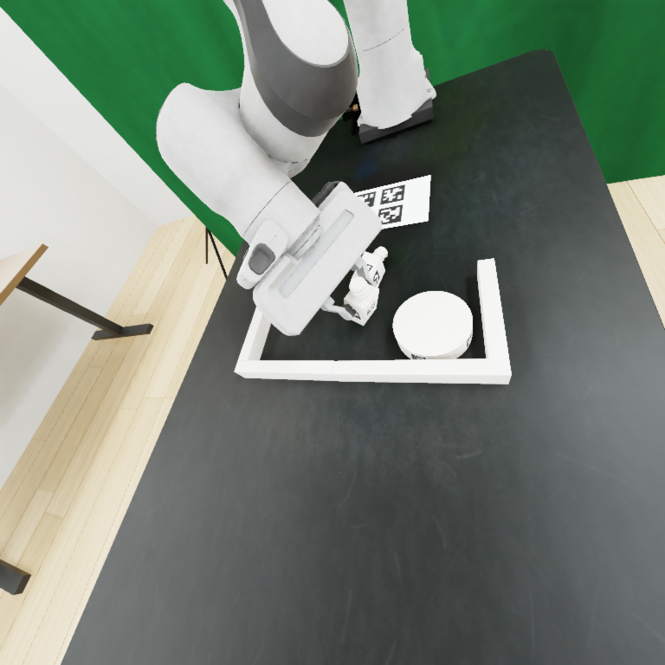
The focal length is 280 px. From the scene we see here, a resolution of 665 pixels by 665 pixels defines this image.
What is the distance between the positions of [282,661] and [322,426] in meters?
0.229

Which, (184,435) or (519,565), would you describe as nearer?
(519,565)

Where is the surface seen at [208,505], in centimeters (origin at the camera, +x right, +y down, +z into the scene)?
(-17.4, 24.2, 39.3)

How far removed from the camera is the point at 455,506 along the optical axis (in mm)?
289

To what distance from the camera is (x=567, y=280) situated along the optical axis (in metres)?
0.358

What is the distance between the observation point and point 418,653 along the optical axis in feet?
0.817

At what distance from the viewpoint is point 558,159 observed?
0.457m

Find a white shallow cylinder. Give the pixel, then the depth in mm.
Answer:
(418,323), 373 mm

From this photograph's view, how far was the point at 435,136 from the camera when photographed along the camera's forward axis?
24.16 inches

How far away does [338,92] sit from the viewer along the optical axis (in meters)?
0.246

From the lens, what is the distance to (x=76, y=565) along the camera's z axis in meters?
1.287

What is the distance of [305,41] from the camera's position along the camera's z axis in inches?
8.58

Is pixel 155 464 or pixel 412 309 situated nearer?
pixel 412 309

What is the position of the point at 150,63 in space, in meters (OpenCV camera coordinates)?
(-0.716, -1.056, 1.103)

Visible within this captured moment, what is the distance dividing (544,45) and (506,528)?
1362 millimetres

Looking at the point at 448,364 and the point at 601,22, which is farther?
the point at 601,22

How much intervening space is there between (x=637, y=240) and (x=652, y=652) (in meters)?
1.379

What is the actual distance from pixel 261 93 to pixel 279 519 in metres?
0.454
